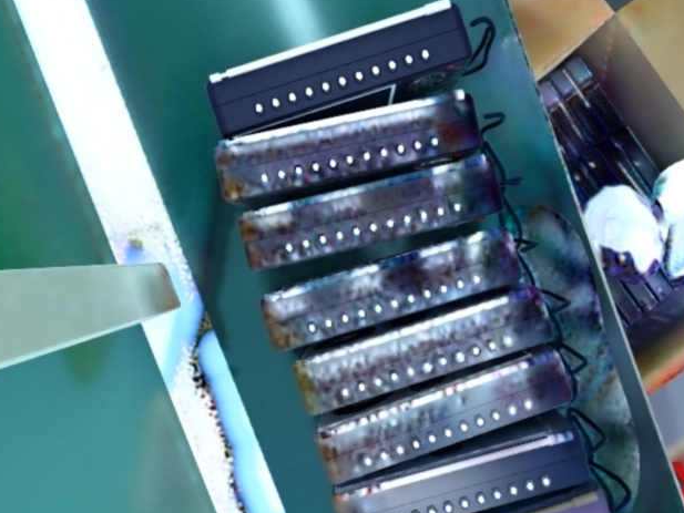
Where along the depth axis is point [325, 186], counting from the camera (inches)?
Around 14.0 in
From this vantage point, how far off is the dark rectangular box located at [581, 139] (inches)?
Around 38.9 in
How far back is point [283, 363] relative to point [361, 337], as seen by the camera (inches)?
Around 2.3 in
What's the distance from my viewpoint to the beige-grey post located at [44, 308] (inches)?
Around 9.7 in
